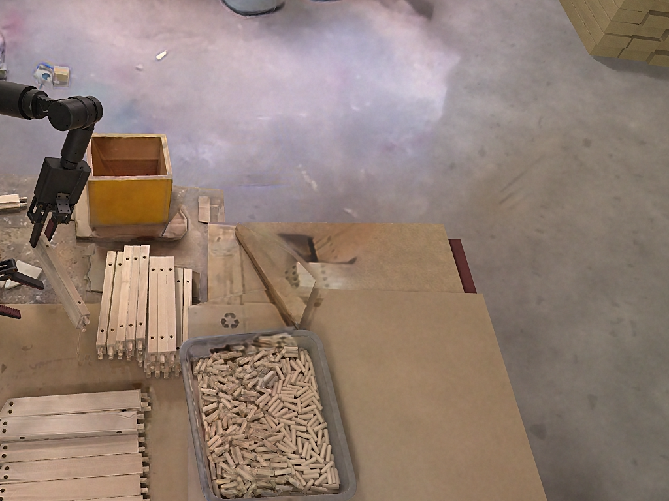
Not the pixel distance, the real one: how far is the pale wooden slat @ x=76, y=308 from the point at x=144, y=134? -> 0.57 metres
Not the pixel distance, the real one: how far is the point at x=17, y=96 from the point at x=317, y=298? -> 0.82 metres
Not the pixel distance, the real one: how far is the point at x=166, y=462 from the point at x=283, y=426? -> 0.26 metres
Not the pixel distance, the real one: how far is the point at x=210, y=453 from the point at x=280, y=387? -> 0.22 metres
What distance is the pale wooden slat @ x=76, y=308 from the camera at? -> 1.50 metres
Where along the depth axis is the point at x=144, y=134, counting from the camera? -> 1.87 metres
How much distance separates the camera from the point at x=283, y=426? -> 1.52 metres
